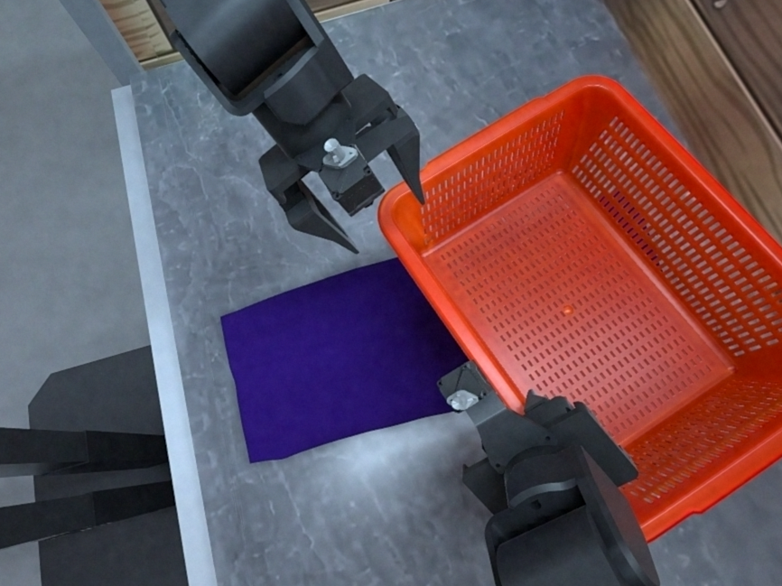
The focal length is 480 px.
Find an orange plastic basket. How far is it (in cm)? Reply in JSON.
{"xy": [535, 265], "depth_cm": 52.9}
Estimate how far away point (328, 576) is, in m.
0.528
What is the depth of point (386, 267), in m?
0.618
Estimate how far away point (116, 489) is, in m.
0.786
